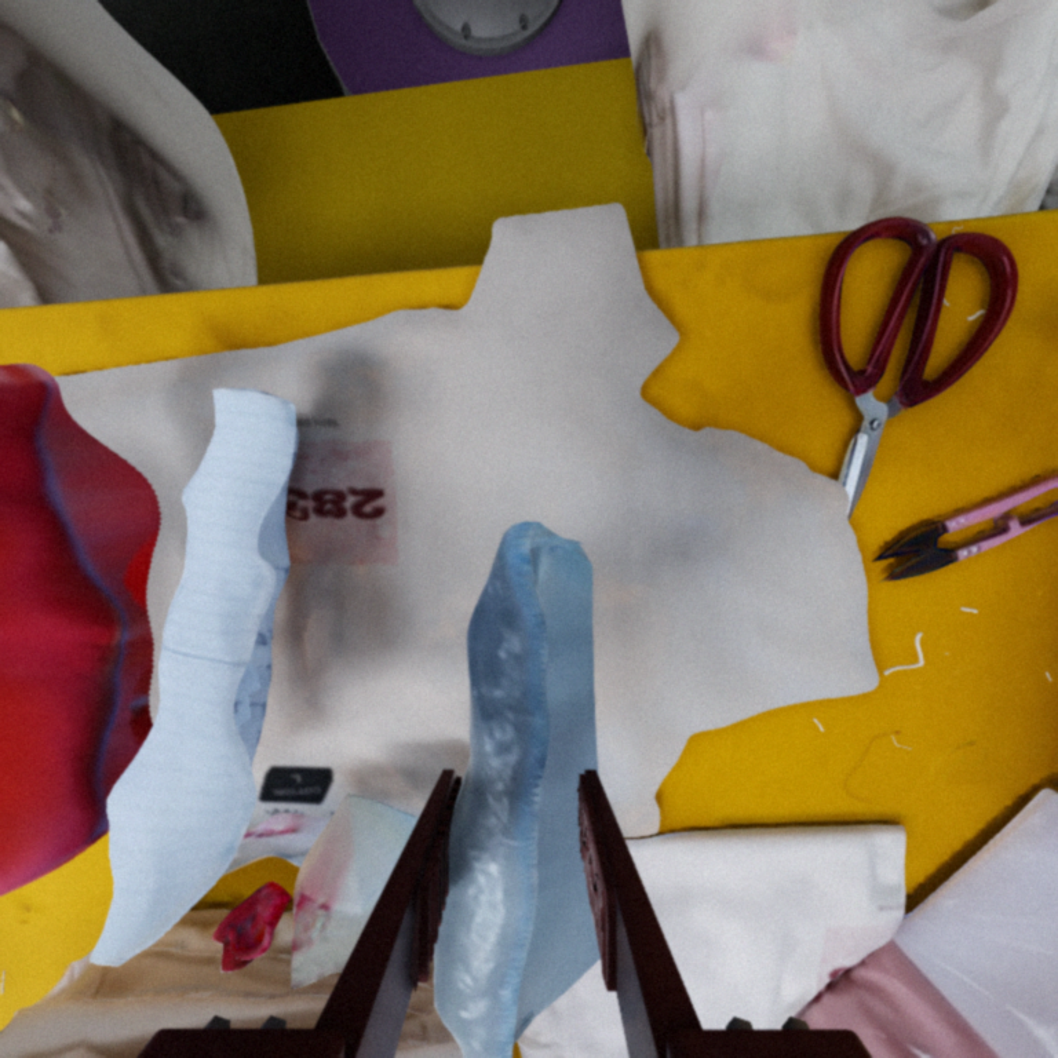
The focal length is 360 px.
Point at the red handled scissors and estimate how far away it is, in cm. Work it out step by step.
Location: (940, 255)
Opposite edges: (819, 295), (940, 393)
Size in the image = sqrt((940 - 819)^2 + (393 - 295)^2) = 156 px
True size: about 8.0 cm
Depth = focal length * true size / size in the image = 360 * 8.0 / 156 = 18.5 cm
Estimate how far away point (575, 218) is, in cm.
17.9
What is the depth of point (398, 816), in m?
0.19
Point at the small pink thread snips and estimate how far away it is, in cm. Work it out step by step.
Location: (1003, 524)
Opposite edges: (961, 509), (979, 553)
Size in the image = sqrt((979 - 961)^2 + (553 - 509)^2) = 48 px
True size: about 2.5 cm
Depth = focal length * true size / size in the image = 360 * 2.5 / 48 = 18.8 cm
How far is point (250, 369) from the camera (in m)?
0.19
